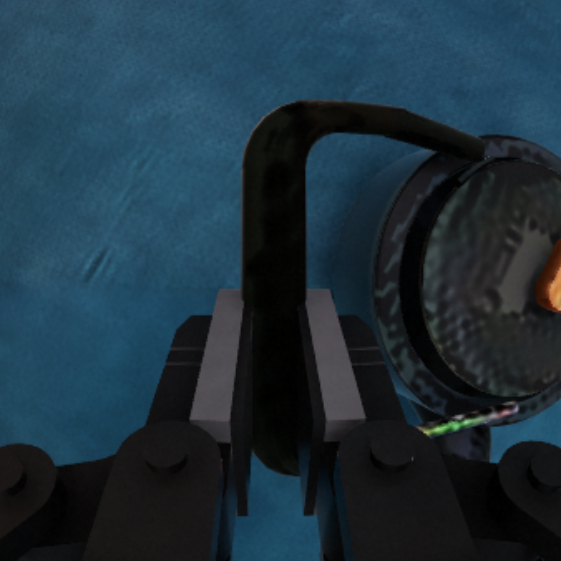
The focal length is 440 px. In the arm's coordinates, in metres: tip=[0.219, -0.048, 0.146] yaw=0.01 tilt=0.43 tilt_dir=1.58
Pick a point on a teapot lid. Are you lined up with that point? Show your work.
Teapot lid: pixel (495, 294)
Where the gripper would land: (270, 307)
Error right in the picture: about 0.056 m
Error up in the picture: about 0.009 m
Picture right, in the arm's axes = (cos(yaw), sin(yaw)) = (cos(0.01), sin(0.01)) = (1.000, 0.010)
Picture up, in the arm's axes = (-sin(yaw), cos(yaw)) = (-0.010, 1.000)
Move = error right * picture right + error up * picture up = 0.056 * (1.000, 0.010) + 0.009 * (-0.010, 1.000) = (0.056, 0.010) m
Goal = tip + move = (0.219, -0.048) + (0.056, 0.010) = (0.275, -0.038) m
Length of the move = sqrt(0.056^2 + 0.010^2) = 0.057 m
Lined up (within 0.02 m)? 0.057 >= 0.02, so no
